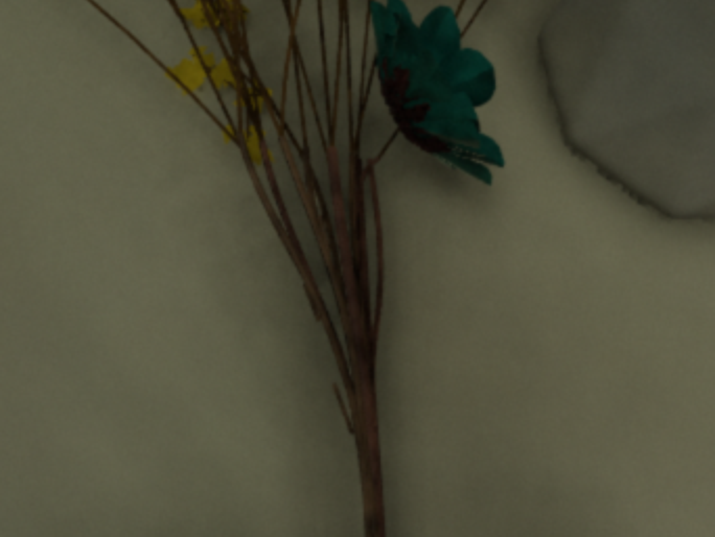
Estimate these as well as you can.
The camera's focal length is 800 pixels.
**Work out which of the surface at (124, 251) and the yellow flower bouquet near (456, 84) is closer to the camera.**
yellow flower bouquet near (456, 84)

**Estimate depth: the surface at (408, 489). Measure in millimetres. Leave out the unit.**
149

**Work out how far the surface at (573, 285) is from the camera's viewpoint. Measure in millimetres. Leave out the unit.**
177

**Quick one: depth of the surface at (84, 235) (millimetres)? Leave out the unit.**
152

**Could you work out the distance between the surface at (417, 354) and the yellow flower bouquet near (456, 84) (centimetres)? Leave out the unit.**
6

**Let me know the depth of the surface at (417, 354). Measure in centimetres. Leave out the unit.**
16

